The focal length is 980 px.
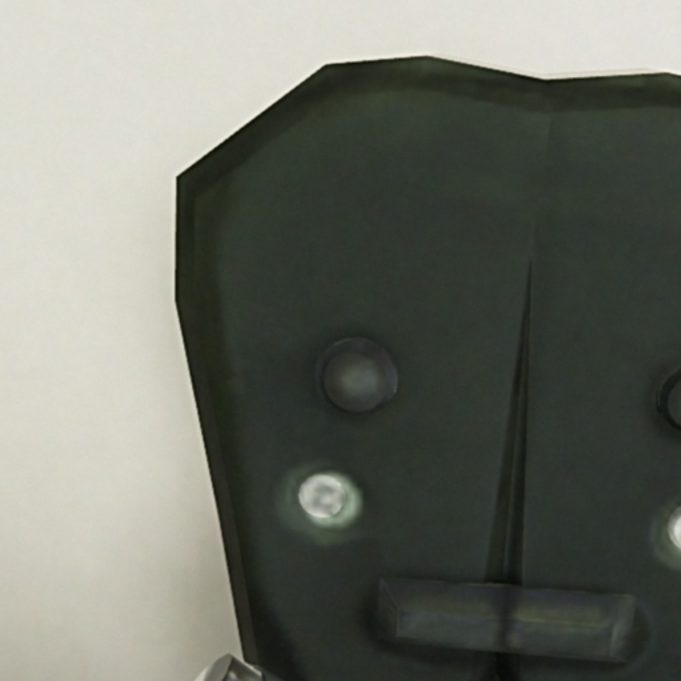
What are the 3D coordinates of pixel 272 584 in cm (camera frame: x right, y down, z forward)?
(-0.6, 2.0, 7.9)

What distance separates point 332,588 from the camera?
78 mm

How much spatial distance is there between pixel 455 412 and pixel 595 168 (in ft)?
0.065

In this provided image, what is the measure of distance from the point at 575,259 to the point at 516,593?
0.027m

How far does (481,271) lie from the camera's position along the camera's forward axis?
69mm

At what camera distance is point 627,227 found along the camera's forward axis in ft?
0.217

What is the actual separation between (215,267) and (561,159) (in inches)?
0.99

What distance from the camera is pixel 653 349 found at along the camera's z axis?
0.068m

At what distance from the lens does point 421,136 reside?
0.067 metres

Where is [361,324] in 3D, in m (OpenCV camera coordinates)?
(0.002, -0.001, 0.071)

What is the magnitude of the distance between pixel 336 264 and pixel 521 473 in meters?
0.021

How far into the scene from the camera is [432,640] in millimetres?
76

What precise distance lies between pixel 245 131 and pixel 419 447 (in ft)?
0.083

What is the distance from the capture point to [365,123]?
0.221 feet

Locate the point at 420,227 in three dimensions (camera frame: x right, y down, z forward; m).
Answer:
(0.006, -0.008, 0.069)

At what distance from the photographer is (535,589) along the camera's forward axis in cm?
7.5

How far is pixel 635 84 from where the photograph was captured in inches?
2.56
